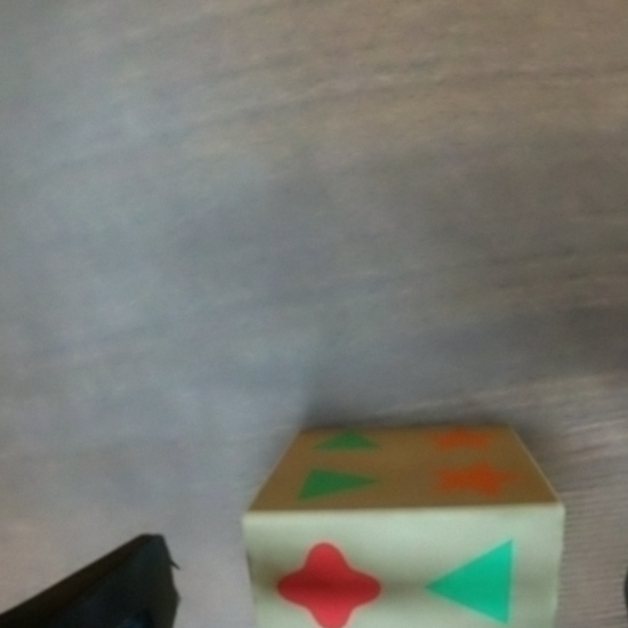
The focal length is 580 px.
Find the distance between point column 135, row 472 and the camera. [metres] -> 0.14
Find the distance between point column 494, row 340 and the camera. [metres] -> 0.12
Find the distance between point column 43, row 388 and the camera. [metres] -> 0.14
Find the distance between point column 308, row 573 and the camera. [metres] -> 0.08
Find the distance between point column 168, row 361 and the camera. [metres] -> 0.14
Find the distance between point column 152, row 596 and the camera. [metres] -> 0.09
